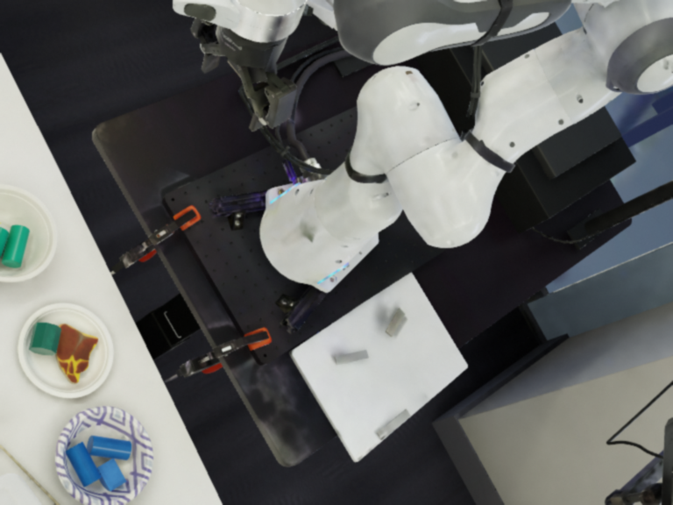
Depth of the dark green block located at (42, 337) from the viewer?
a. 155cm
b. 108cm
a. 155cm
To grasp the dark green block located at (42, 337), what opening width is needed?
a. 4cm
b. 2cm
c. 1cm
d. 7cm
a. 4cm
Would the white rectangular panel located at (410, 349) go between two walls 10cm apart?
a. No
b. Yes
a. No
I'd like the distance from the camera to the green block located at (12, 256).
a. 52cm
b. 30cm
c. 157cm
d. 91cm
c. 157cm
